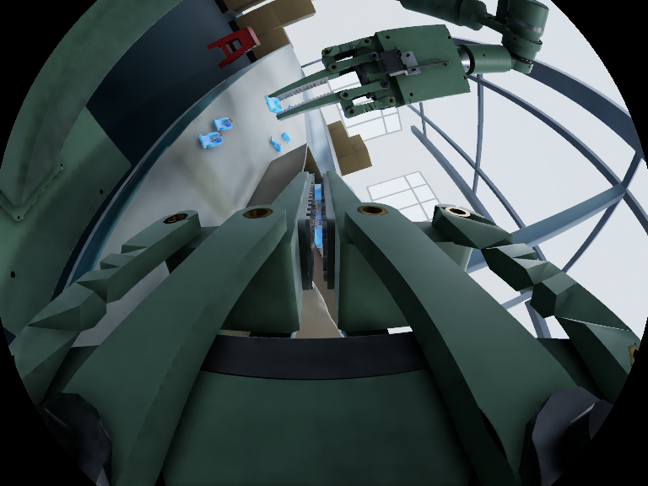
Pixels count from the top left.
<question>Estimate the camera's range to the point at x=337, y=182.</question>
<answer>approximately 8.8 centimeters</answer>
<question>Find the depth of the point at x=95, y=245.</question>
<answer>approximately 8.5 centimeters</answer>
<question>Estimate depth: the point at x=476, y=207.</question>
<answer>approximately 147.5 centimeters</answer>
